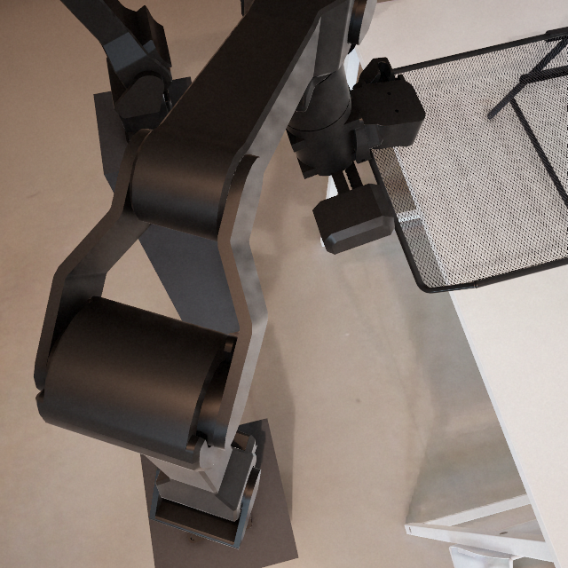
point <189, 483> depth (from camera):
0.386 meters
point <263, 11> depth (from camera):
0.282 meters
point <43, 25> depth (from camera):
1.853 meters
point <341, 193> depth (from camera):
0.452 meters
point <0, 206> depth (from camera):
1.567 meters
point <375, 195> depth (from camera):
0.445 meters
